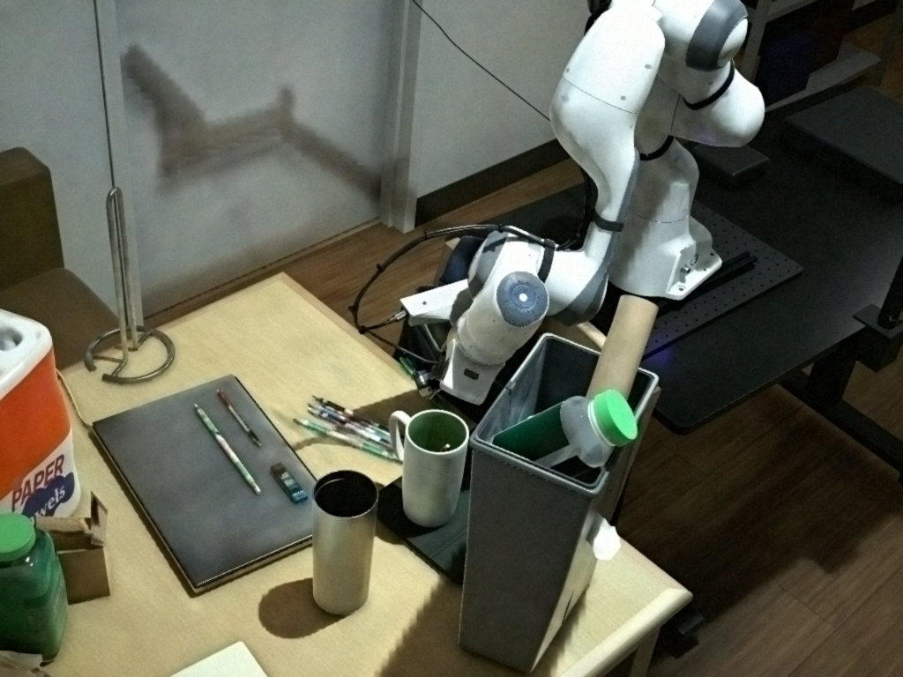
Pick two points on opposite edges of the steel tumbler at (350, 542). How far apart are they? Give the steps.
Actual size: about 7.6 cm
Opposite edges: (312, 542), (373, 542)
Size in the image = 373 - 312 = 61 px
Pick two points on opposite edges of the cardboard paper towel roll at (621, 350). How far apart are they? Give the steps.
Actual size: about 4.6 cm
Opposite edges: (604, 344), (641, 357)
Size in the image = sqrt((641 - 604)^2 + (357 - 344)^2) = 39 px
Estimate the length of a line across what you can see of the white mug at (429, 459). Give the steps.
Actual size: about 16.5 cm
Opposite edges: (429, 410), (429, 526)
Size in the image = 526 - 410 = 116 px
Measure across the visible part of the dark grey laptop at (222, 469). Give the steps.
Actual size: about 23.4 cm
Opposite edges: (147, 517), (280, 433)
Size in the image = sqrt((280 - 147)^2 + (517 - 433)^2) = 157 px
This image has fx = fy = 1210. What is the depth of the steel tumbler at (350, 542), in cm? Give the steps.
Distance = focal length * actual size / size in the image = 1210 * 7.6 / 61 = 150.8 cm
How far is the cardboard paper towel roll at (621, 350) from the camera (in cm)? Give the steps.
Distance = focal length * actual size / size in the image = 1210 * 4.6 / 39 = 142.7 cm
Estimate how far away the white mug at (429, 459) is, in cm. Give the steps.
Distance = focal length * actual size / size in the image = 1210 * 16.5 / 116 = 172.1 cm
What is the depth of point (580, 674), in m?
1.520
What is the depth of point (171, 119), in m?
2.842
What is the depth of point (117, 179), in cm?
269.7
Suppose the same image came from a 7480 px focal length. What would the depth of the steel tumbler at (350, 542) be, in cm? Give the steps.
Distance = focal length * actual size / size in the image = 7480 * 7.6 / 61 = 931.9 cm
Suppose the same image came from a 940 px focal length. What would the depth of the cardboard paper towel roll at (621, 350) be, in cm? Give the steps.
Distance = focal length * actual size / size in the image = 940 * 4.6 / 39 = 110.9 cm
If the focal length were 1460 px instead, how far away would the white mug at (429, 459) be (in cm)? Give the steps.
Distance = focal length * actual size / size in the image = 1460 * 16.5 / 116 = 207.7 cm
